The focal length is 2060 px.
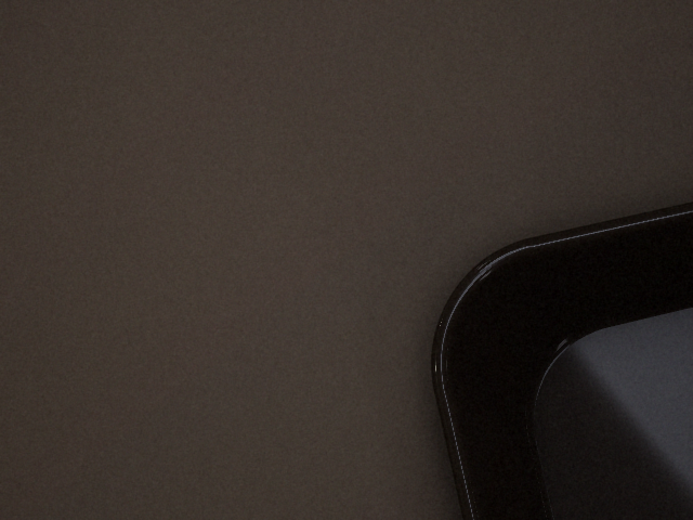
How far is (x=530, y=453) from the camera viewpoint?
0.462 m

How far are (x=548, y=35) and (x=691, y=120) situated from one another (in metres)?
0.039

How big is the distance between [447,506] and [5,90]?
0.145 meters

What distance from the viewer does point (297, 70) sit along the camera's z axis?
19.15 inches

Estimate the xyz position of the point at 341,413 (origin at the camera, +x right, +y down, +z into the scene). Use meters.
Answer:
(-0.001, 0.035, 0.473)

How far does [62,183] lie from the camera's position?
1.605 feet

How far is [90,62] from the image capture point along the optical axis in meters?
0.493

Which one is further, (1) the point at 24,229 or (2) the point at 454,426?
(1) the point at 24,229

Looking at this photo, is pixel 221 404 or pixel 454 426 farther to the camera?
pixel 221 404

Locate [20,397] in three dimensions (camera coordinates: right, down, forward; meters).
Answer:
(-0.076, 0.032, 0.483)

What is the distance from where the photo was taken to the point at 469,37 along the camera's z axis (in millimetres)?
483

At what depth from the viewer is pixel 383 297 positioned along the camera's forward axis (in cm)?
47.6

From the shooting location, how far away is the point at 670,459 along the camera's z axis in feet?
1.506

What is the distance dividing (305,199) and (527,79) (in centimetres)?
5.9

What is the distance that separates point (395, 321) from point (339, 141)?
4.4 centimetres

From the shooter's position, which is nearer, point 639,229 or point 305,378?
point 639,229

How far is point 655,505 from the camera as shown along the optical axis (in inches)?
18.03

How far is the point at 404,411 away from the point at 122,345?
0.068 meters

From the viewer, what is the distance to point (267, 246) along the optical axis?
0.481 meters

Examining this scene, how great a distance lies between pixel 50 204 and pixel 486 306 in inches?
4.35

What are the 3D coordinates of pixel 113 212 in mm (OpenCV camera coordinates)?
(-55, -11, 487)
